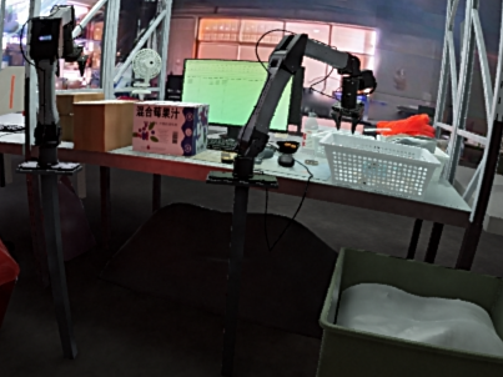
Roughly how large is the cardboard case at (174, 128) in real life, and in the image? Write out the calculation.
True size ≈ 29.2 cm
Edges: (133, 125), (207, 131)
Apparent size = √((207 - 133)² + (131 - 125)²) = 74 px
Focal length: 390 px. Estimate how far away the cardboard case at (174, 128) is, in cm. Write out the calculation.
Depth = focal length · true size / apparent size = 390 · 29.2 / 74 = 153.9 cm
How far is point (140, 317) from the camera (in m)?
1.703
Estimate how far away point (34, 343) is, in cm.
140.7
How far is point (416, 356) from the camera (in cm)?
79.4
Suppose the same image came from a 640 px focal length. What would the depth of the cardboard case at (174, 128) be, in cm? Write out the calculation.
Depth = focal length · true size / apparent size = 640 · 29.2 / 74 = 252.5 cm
